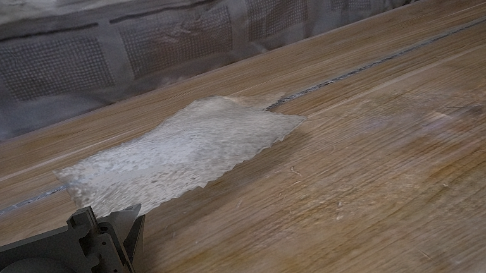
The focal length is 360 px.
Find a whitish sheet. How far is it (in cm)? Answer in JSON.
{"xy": [154, 177], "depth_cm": 36.7}
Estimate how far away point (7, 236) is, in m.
0.39
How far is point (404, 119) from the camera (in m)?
0.43
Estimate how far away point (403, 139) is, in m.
0.40
